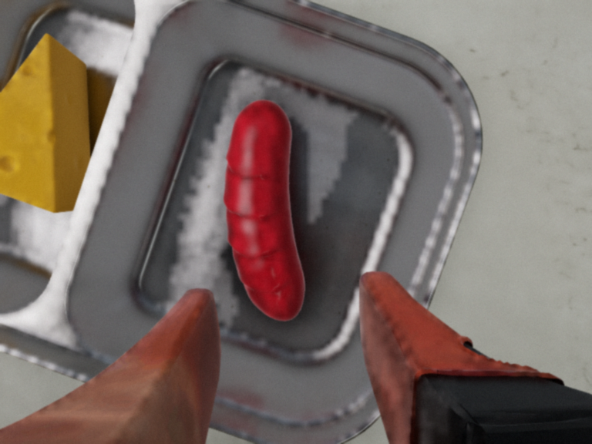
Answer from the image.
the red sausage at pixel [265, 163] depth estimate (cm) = 19.3
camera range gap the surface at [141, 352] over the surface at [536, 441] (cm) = 3.4
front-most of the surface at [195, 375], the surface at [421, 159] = surface at [195, 375]
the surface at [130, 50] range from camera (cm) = 17.2
